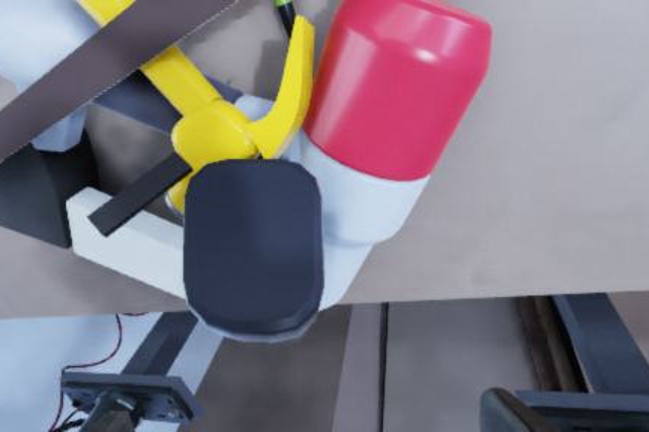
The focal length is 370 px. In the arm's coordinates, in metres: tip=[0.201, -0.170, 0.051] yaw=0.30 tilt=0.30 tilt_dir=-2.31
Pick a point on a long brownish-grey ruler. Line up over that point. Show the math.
Long brownish-grey ruler: pixel (77, 87)
Going straight down, the gripper lands at: (356, 197)
Gap right in the picture ≈ -0.152 m
Gap up in the picture ≈ 0.045 m
Picture right, in the arm's axes = (cos(yaw), sin(yaw)) = (cos(0.30), sin(0.30)) = (0.955, 0.296)
Picture up, in the arm's axes = (-sin(yaw), cos(yaw)) = (-0.296, 0.955)
Move = gap right · picture right + gap up · picture up = -0.152 · (0.955, 0.296) + 0.045 · (-0.296, 0.955) = (-0.158, -0.002) m
Goal = tip + move = (0.201, -0.170) + (-0.158, -0.002) = (0.043, -0.172) m
Length of the move = √((-0.158)² + (-0.002)²) = 0.158 m
Already lined up (within 0.02 m)? 0.158 ≥ 0.02, so no
